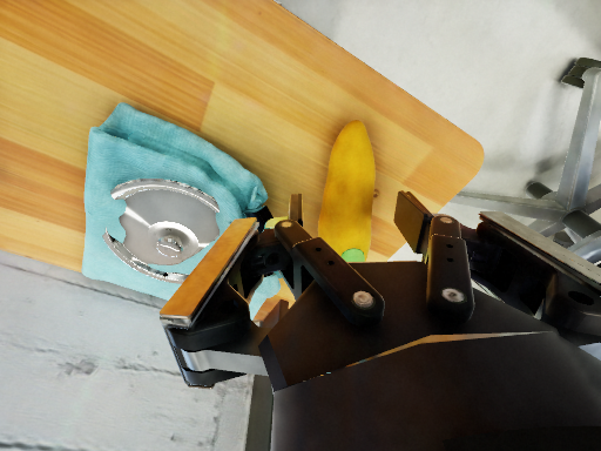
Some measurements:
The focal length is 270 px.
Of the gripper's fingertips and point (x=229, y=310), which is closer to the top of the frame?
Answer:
the gripper's fingertips
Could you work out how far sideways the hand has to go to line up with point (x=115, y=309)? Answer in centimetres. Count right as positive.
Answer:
-18.8
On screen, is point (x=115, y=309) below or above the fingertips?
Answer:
below
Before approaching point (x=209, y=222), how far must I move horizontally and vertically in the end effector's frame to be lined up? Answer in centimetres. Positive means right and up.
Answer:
[-9.3, -1.8]
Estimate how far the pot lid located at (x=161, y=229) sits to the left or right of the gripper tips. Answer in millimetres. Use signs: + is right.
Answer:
-127
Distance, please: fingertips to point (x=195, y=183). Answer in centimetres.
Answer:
9.8
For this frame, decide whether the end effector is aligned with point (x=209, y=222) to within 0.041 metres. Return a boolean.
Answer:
false
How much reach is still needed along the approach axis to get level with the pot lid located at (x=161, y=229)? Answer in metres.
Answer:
0.006
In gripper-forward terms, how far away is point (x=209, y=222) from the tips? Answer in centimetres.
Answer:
0.8
